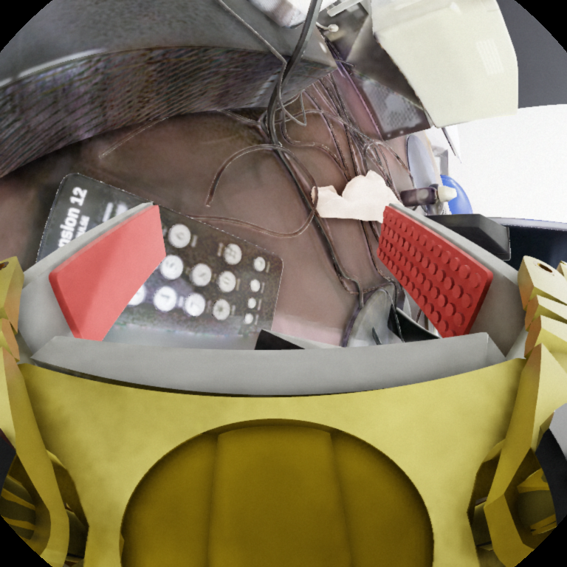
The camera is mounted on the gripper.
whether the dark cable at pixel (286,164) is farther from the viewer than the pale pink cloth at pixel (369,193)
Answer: No
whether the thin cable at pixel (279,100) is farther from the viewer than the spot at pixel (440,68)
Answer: No
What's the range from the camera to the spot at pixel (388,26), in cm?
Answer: Roughly 18.5 centimetres
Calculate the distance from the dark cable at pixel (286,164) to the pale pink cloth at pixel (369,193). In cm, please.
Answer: Roughly 13.6 centimetres
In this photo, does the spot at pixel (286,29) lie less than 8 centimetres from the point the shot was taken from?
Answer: No
